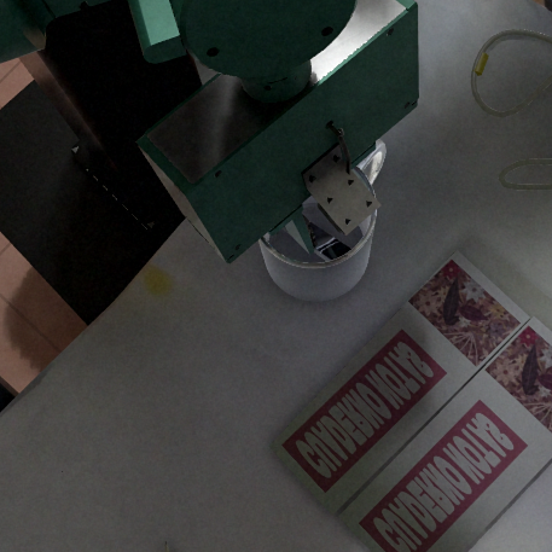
Operator: Measure the straight-line distance from point [36, 282] to point [29, 152]. (Unit: cm) Roughly is fine. Say it as you would aloud.
Robot: forty-one centimetres
Operator: Measure the straight-line distance from point [290, 75] to point [505, 433]. (Unit: cm) Roughly is fine. Say it as you would aloud.
Robot: thirty-three centimetres
Operator: Measure the straight-line distance from point [34, 202] to point [535, 430]. (Unit: cm) Roughly is fine. Say it as you would aloud.
Robot: seventy-five centimetres
Operator: How far is point [535, 430] from me, looking through this camera? (Unit: cm) Roughly is fine. Say it as you would aloud.
Robot: fifty-five centimetres
Operator: Could you figure out which of point [34, 202] and point [290, 75] is farther away?
Robot: point [34, 202]
Operator: i need the depth for point [189, 156]
(Unit: cm) Roughly is fine. Say it as you would aloud.
Robot: thirty-six centimetres
Operator: So how far away from us is point [36, 282] in this picture? (Unit: cm) Roughly is fine. Say it as you would aloud.
Robot: one hundred forty-one centimetres
